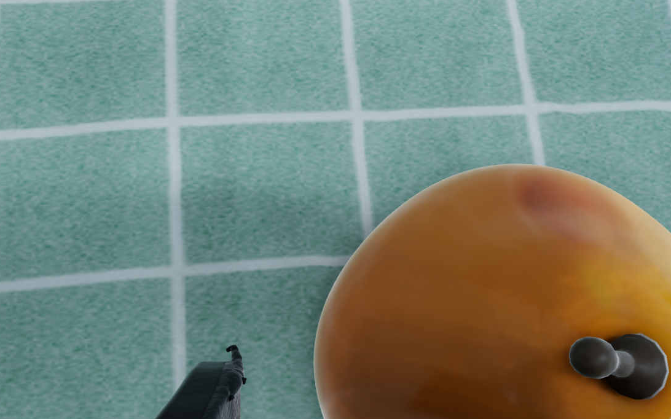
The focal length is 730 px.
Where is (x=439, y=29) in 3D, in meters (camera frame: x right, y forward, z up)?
(0.029, 0.204, 0.050)

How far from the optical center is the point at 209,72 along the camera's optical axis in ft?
0.639

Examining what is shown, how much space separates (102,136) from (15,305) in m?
0.046

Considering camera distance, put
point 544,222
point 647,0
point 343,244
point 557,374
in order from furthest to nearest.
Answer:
1. point 647,0
2. point 343,244
3. point 544,222
4. point 557,374

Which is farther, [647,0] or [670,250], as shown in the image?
[647,0]

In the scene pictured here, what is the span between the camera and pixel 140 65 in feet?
0.637

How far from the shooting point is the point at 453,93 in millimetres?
198

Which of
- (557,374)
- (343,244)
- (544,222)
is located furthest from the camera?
(343,244)

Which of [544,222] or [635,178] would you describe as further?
[635,178]

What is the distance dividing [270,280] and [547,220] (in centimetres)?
8.4

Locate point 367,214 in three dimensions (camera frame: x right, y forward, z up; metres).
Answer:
(0.008, 0.187, -0.001)

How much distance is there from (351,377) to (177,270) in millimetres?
71

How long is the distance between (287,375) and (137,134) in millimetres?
72

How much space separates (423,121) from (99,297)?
93mm

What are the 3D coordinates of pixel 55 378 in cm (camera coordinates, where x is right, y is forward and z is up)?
(-6.5, 17.0, -3.9)

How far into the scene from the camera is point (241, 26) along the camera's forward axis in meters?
0.200

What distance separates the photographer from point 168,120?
0.190 metres

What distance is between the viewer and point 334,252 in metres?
0.183

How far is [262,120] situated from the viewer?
192 mm

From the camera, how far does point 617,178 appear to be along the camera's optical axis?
0.636 ft

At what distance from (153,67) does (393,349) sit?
0.376 ft

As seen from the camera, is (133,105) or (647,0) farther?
(647,0)

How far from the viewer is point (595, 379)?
0.091 m
